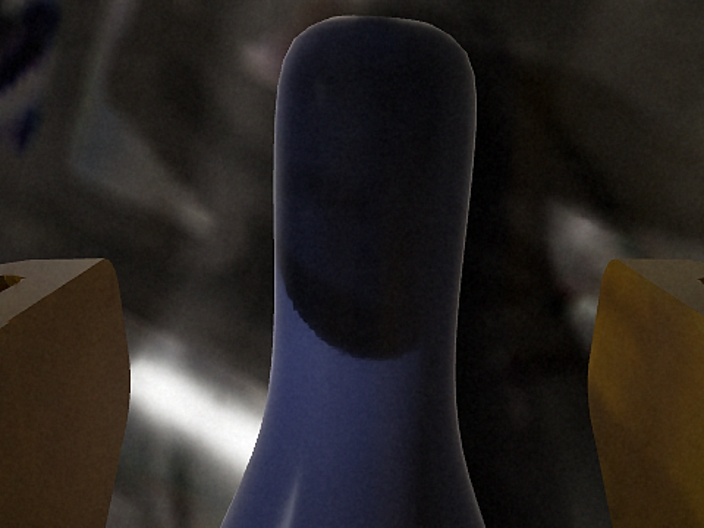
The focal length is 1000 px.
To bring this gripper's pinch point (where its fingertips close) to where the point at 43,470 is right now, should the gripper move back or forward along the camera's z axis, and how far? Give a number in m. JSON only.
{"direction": "back", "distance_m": 0.016}

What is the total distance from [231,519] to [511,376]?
34 millimetres

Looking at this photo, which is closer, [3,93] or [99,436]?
[99,436]

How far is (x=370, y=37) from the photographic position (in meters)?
0.09

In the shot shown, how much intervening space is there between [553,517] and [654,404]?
0.05 meters

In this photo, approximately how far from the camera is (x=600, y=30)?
9.9cm

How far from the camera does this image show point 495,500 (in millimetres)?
116

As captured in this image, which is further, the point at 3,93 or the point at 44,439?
the point at 3,93

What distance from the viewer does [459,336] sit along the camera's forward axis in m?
0.11

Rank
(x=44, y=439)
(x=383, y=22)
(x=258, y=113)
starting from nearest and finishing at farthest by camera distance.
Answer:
(x=44, y=439)
(x=383, y=22)
(x=258, y=113)

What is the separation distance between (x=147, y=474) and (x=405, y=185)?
0.06 meters

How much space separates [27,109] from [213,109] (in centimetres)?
2.5

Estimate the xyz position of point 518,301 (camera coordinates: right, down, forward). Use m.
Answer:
(0.018, 0.004, 0.109)

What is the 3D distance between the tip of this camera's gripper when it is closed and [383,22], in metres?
0.03

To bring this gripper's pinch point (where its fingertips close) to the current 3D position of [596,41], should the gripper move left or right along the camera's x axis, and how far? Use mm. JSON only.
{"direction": "right", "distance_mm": 24}

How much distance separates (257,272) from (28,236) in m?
0.03

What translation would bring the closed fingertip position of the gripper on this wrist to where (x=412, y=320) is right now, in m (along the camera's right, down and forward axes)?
(0.006, 0.001, 0.012)

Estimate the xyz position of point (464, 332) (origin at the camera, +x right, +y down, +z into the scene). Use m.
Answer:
(0.013, 0.008, 0.112)

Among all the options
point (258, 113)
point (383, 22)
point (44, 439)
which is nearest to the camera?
point (44, 439)

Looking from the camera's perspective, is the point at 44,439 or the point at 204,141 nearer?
the point at 44,439

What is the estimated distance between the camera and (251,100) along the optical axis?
0.11 meters

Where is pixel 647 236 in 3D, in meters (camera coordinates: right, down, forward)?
(0.030, -0.003, 0.102)

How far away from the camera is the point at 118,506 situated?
0.441 ft

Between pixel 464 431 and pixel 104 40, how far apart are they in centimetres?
6.2

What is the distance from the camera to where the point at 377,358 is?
0.302ft

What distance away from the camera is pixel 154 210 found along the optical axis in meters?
0.12

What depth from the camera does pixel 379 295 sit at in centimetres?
9.1
